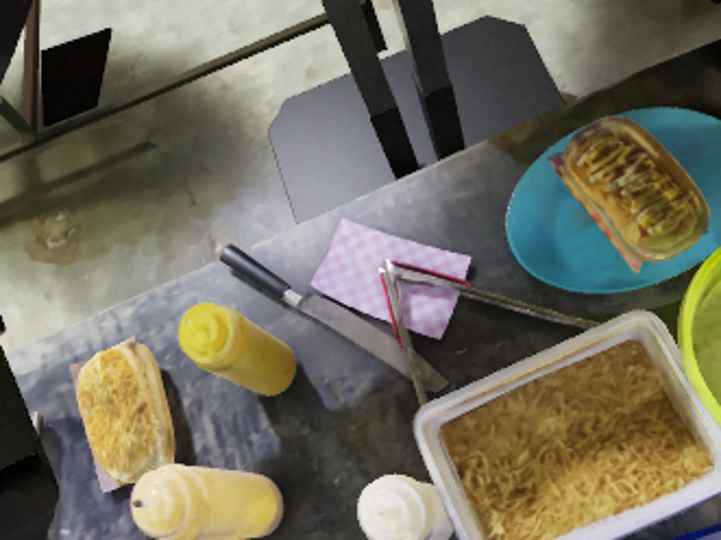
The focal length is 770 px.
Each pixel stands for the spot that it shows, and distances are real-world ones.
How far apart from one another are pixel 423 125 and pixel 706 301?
929 millimetres

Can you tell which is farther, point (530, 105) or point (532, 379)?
point (530, 105)

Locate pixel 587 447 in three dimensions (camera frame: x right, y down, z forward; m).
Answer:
(0.225, 0.176, 0.782)

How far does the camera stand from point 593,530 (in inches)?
28.62

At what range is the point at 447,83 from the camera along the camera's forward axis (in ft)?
4.03

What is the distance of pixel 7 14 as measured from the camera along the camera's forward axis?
575mm

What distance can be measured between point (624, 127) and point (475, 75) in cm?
81.5

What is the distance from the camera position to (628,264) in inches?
32.95

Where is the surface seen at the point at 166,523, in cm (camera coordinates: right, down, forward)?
(-16.1, 21.1, 64.5)

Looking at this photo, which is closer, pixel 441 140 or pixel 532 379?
pixel 532 379

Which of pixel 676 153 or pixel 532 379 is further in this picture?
pixel 676 153

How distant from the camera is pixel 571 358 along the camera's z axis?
76.9 cm

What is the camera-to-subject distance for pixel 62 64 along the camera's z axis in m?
1.99

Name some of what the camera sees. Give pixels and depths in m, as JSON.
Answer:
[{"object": "knife", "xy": [249, 264], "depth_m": 0.932}, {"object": "hot dog bun", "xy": [632, 183], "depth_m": 0.825}, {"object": "pink checked sheet", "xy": [360, 247], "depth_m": 0.926}, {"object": "white plastic tub", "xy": [445, 477], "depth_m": 0.754}]

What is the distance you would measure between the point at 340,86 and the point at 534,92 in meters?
0.42

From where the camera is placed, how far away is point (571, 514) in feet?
2.51

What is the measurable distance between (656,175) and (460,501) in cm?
39.8

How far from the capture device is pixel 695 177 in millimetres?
864
